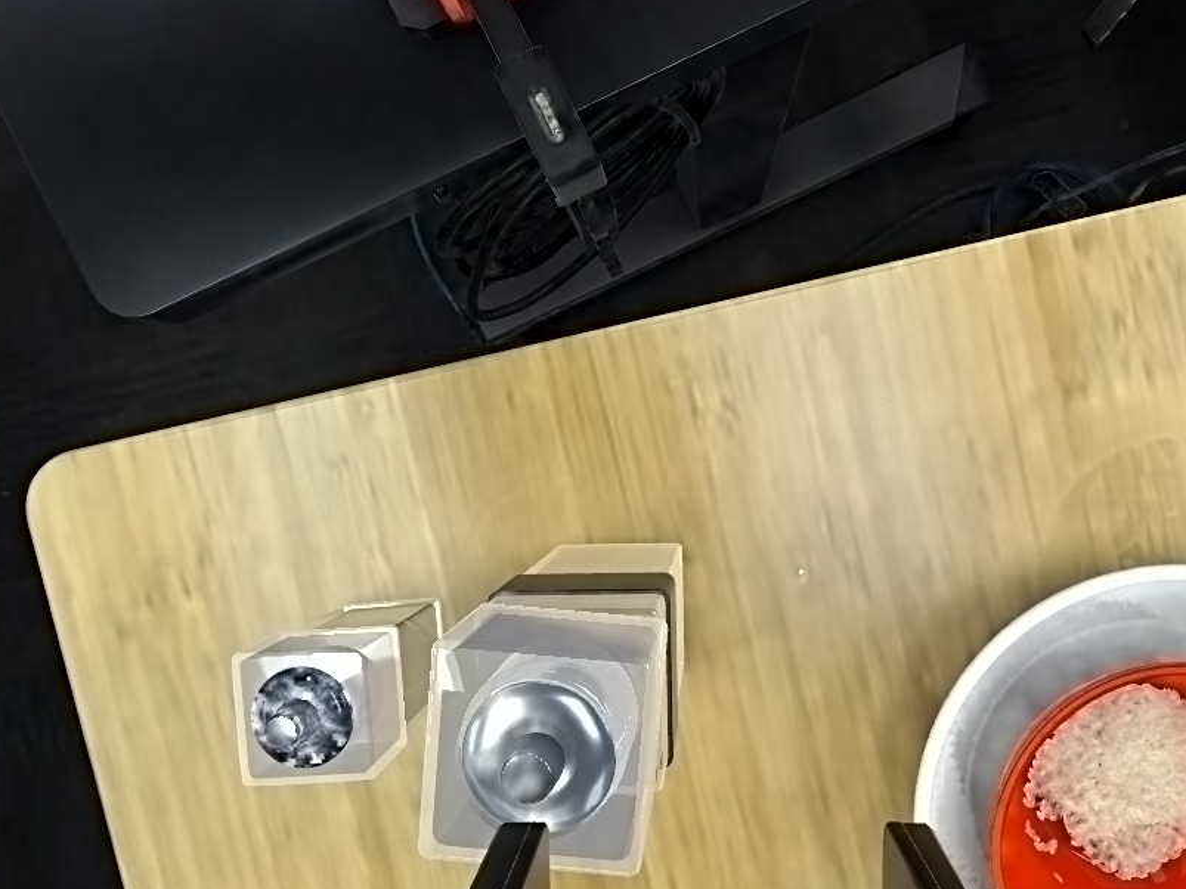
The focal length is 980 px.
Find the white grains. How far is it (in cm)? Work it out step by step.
Position in the image: (1086, 821)
Edges: (1073, 791), (1111, 837)
Size in the image = √((1111 − 1073)² + (837 − 791)²) = 60 px
Physical size ≈ 2.1 cm
Depth = focal length × physical size / size in the image = 980 × 2.1 / 60 = 34.3 cm
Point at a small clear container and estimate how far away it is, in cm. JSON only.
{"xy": [369, 699], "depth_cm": 26.9}
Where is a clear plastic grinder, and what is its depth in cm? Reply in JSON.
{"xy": [588, 694], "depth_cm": 19.2}
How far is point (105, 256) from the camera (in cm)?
33.9
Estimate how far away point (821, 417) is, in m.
0.341
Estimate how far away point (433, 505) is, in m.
0.345
